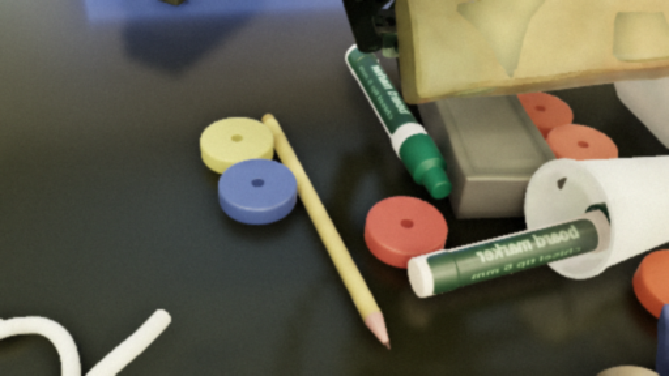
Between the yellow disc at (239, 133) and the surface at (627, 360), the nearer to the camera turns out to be the surface at (627, 360).
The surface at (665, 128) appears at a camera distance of 33.6 cm.
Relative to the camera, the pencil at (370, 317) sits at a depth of 25.3 cm.
